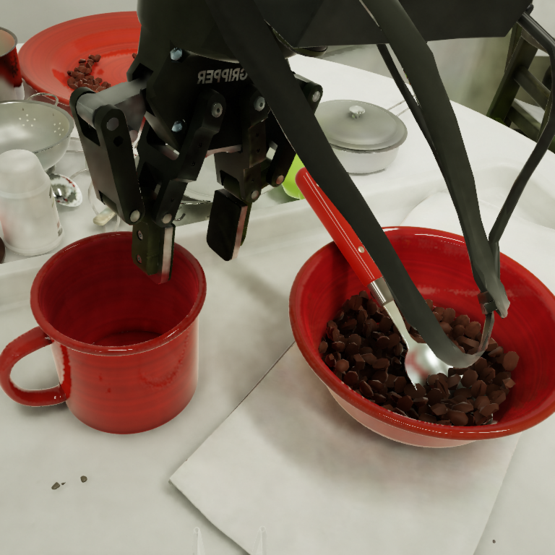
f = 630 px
### distance from camera to the small white shaker at (30, 221)?
A) 259 mm
B) 1330 mm
C) 771 mm
D) 447 mm
D) 447 mm

### Tell me the distance between the small white shaker at (30, 221) and the red mug at (134, 350).
A) 113 mm
B) 198 mm
B) 198 mm

### How far back from the red mug at (134, 350) is point (365, 140) along the optical axis?
A) 392 mm
B) 266 mm
B) 266 mm

